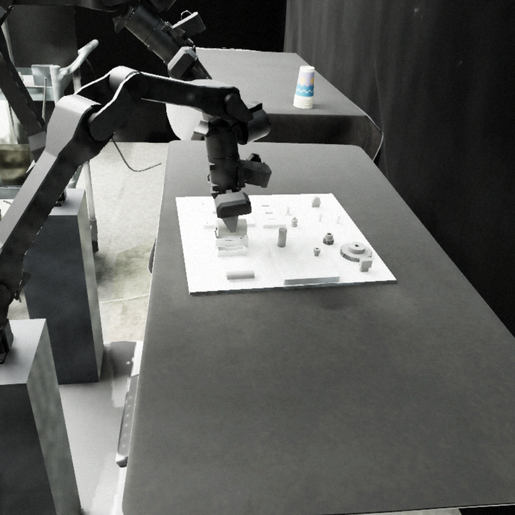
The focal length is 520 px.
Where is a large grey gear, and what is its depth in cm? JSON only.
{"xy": [354, 250], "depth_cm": 100.9}
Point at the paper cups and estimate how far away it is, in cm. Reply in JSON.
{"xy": [302, 92], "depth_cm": 193.0}
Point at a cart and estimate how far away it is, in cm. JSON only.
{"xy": [52, 96], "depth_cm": 172.3}
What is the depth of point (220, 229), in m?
1.00
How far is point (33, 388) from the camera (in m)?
0.73
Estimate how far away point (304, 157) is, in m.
1.50
